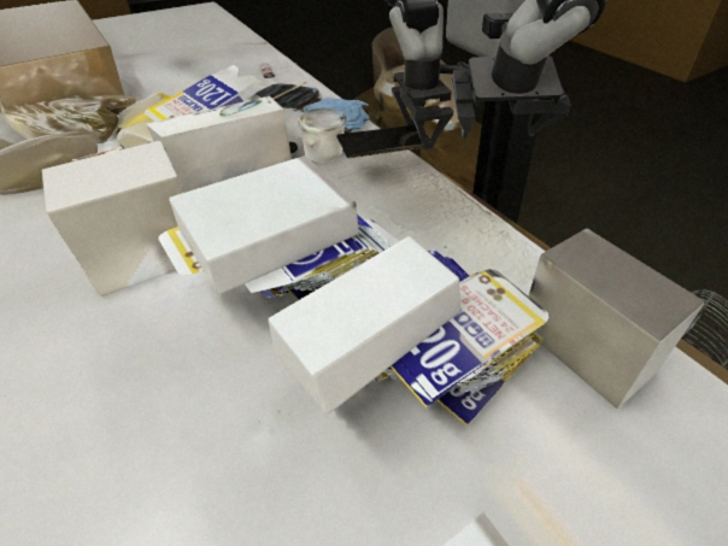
Figure out the depth difference between the flat black slab at column 387, row 142 and the closer white block at column 406, row 277
Use cm. Number only.

31.5

how far apart the spot at column 434, row 481 and the white block at column 406, row 277
Use cm. Number only.

20.8

For this image, determine the depth of the brown cardboard box at column 50, row 60. Use cm. Number only.

100.3

Looking at this photo, what's the depth of the grey block at column 624, row 297? Use cm. Number only.

46.0

Which sits further from the lens, the white tub at column 328, row 142 or the spot at column 434, row 481?

white tub at column 328, row 142

